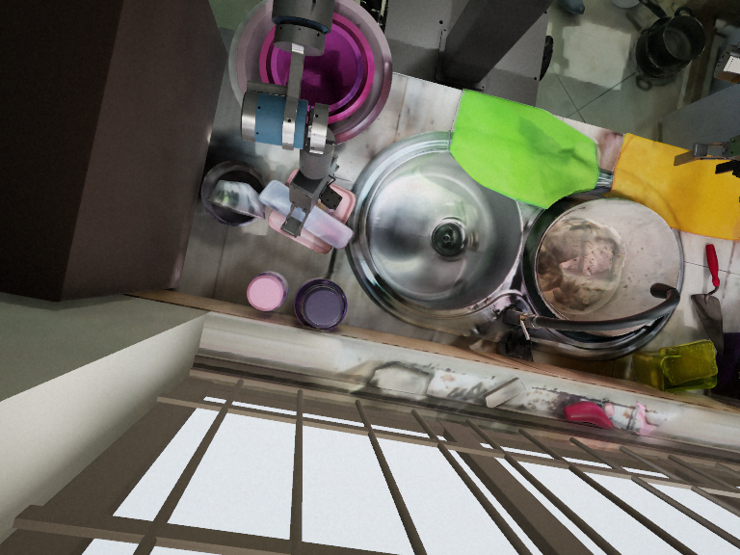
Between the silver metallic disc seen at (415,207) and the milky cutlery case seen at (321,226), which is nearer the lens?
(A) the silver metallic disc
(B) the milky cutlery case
B
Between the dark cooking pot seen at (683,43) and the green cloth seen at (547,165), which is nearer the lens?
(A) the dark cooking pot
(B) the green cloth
B
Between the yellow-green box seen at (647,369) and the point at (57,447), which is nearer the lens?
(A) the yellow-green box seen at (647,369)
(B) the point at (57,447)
B
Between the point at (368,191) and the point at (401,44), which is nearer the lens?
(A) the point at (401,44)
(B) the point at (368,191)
B
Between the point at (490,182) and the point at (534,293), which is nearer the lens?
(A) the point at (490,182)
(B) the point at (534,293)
A
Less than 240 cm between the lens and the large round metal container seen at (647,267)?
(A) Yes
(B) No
A
